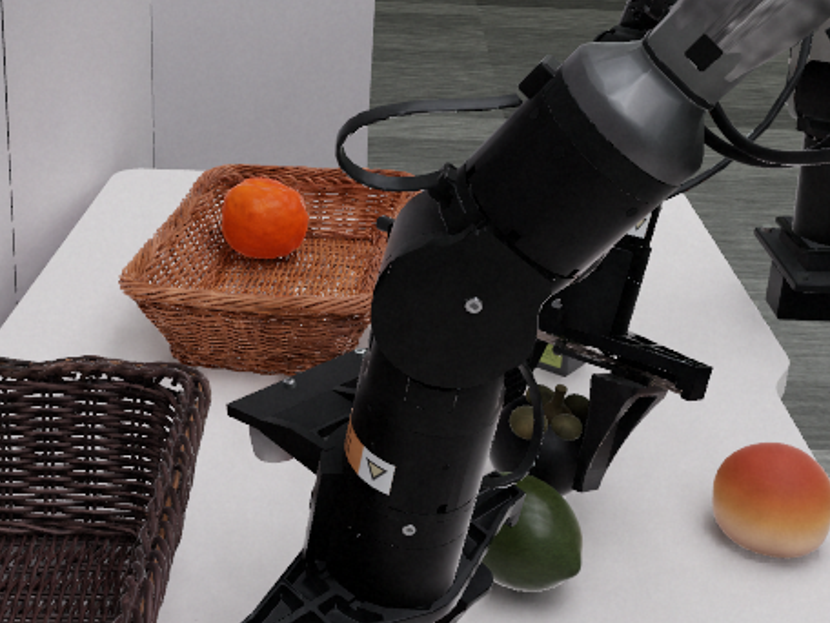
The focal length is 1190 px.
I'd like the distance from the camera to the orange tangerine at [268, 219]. Approximately 0.983 m.
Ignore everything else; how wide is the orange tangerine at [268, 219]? Approximately 0.073 m.
